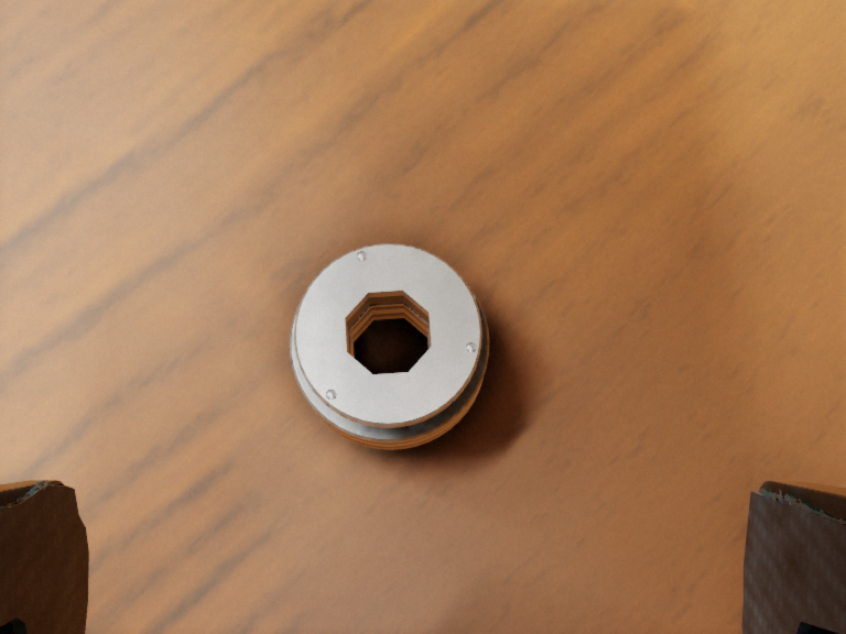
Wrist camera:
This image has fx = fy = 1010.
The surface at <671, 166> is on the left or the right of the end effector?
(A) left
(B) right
(B) right
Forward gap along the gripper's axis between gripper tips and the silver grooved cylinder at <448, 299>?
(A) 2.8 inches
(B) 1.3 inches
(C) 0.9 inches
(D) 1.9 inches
(D) 1.9 inches
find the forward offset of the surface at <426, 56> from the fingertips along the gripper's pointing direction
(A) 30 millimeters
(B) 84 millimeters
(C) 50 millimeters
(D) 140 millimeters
(B) 84 millimeters
